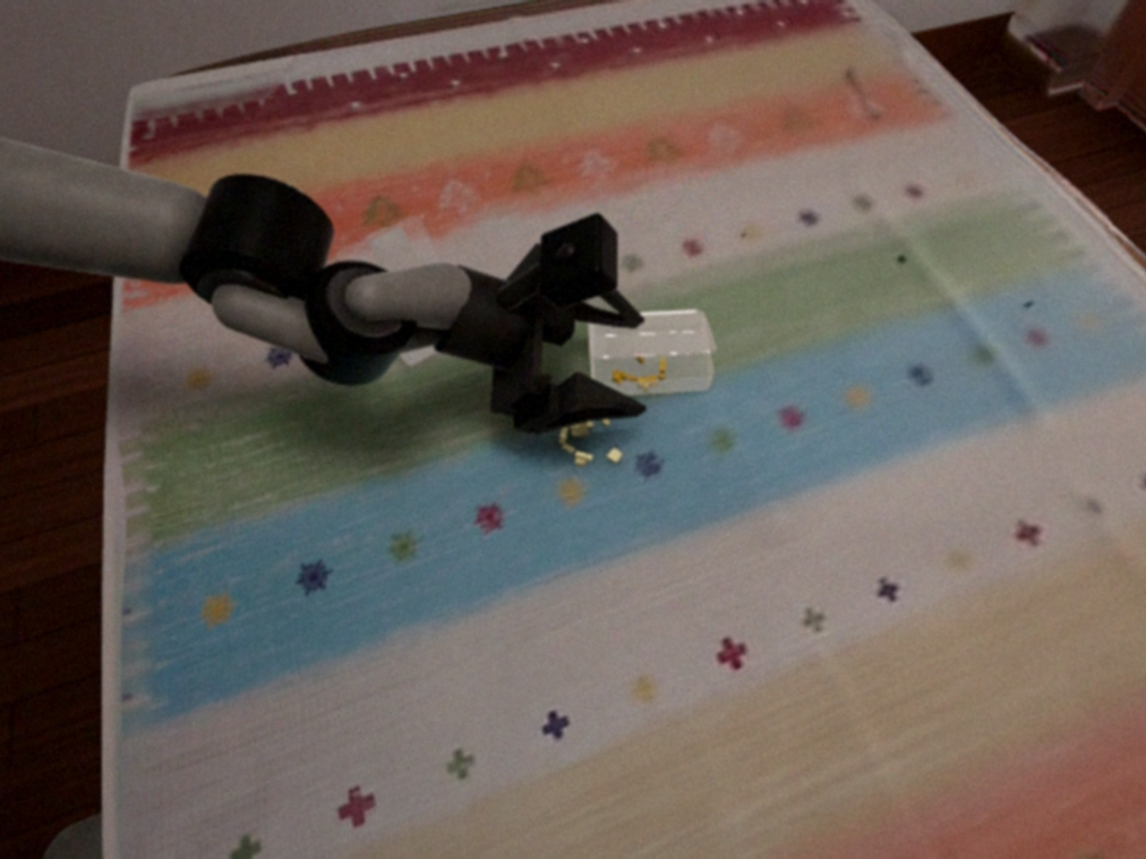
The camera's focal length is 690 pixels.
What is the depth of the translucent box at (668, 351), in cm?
51.3
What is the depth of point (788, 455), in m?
0.53
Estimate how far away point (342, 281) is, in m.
0.37
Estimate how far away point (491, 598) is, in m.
0.46
